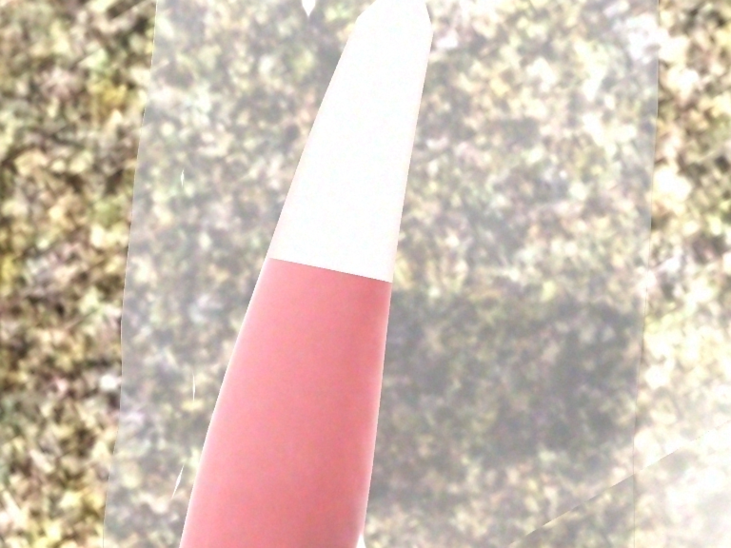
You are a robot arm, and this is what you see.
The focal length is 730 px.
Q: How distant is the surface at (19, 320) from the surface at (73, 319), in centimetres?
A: 1.0 cm
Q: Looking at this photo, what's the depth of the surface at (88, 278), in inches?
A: 5.0 in
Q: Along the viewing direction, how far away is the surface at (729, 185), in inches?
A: 4.9 in
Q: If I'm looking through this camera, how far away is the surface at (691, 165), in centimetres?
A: 12.5 cm
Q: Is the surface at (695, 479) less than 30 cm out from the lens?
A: yep
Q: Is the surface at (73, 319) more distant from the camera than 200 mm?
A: nope
